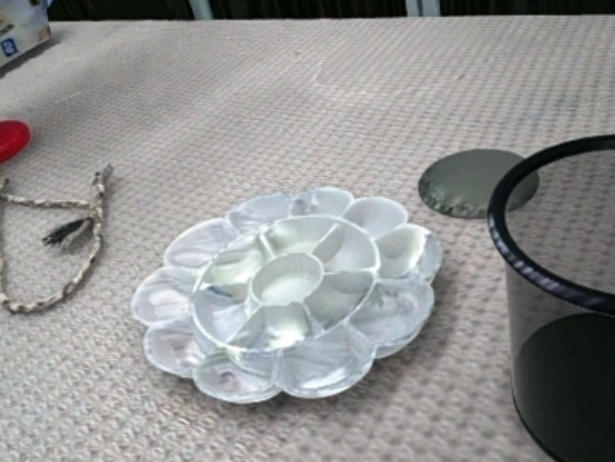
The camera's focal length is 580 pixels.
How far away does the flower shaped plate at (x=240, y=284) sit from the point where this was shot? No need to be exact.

13in

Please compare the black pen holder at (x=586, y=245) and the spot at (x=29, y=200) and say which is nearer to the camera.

the black pen holder at (x=586, y=245)

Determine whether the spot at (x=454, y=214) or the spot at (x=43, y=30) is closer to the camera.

the spot at (x=454, y=214)

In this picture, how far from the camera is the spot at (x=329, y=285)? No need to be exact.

12in

